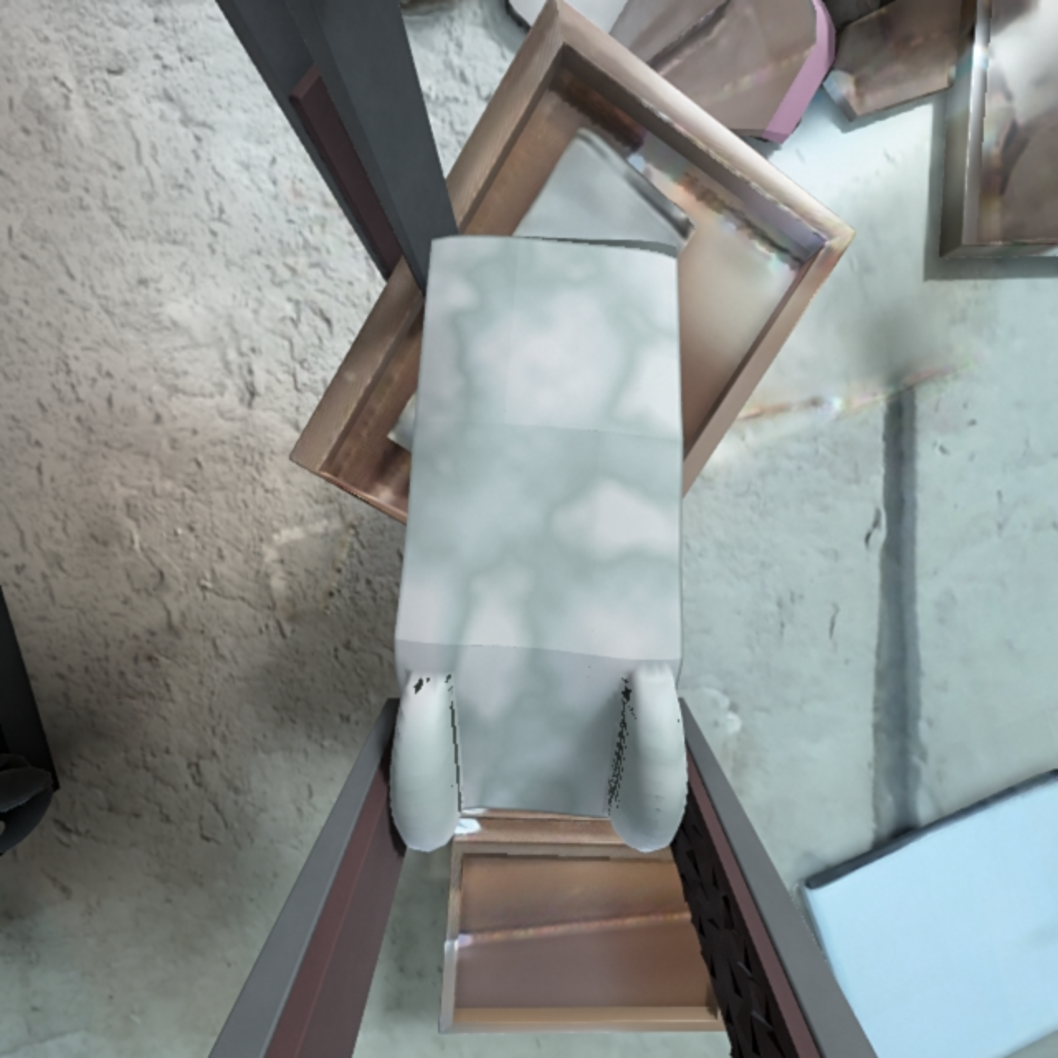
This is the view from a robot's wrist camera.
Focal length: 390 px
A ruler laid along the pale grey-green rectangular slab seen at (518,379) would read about 11.4 centimetres.
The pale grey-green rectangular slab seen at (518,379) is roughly 5.0 centimetres across.
